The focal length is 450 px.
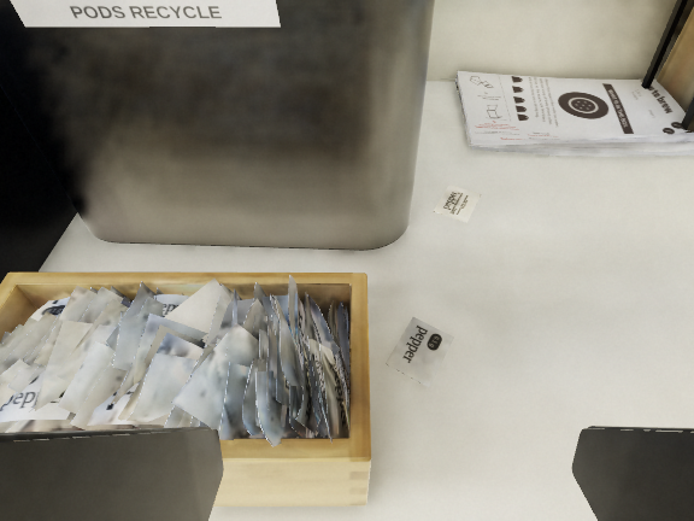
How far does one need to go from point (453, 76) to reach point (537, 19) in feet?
0.30

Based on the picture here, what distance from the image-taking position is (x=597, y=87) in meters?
0.45

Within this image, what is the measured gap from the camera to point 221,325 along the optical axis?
205mm

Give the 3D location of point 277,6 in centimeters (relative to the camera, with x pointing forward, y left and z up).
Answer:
(20.1, 3.1, 11.2)

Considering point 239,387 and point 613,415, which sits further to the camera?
point 613,415

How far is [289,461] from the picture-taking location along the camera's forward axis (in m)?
0.16

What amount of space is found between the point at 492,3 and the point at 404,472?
41.3 centimetres

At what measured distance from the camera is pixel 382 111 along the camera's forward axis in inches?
9.35

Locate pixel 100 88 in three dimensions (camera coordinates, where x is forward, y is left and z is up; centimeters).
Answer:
(23.5, 12.6, 8.8)

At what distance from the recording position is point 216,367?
0.570 ft

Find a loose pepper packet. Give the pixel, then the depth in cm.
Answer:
(417, 341), 26.4 cm

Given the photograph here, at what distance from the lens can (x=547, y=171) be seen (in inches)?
14.73

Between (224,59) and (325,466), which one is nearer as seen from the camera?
(325,466)

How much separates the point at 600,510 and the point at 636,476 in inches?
0.60

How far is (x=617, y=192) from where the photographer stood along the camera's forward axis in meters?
0.36

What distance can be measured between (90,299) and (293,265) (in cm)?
12.8

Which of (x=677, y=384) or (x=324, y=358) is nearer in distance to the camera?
(x=324, y=358)

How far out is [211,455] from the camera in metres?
0.09
